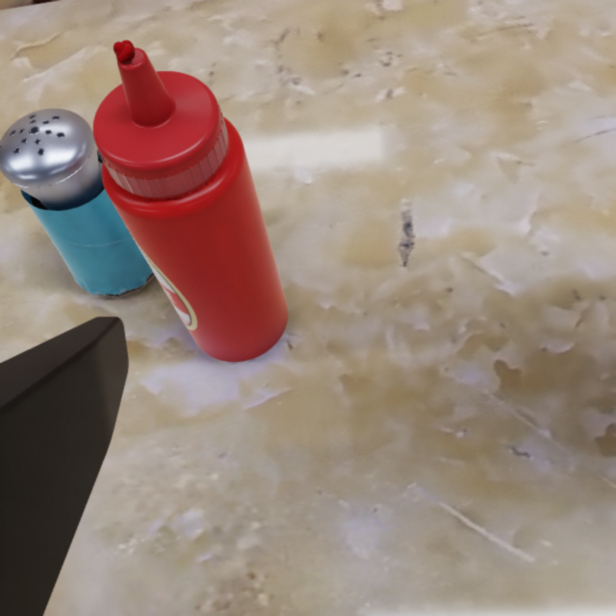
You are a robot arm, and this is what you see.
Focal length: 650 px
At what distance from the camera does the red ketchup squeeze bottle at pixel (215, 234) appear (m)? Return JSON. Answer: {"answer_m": 0.211}
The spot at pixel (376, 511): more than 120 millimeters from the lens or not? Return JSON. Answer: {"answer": true}
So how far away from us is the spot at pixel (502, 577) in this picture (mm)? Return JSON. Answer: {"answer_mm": 242}
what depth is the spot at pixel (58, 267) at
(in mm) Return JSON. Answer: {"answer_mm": 331}
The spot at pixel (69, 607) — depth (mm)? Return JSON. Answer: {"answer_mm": 253}
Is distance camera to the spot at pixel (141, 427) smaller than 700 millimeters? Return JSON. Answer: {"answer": true}
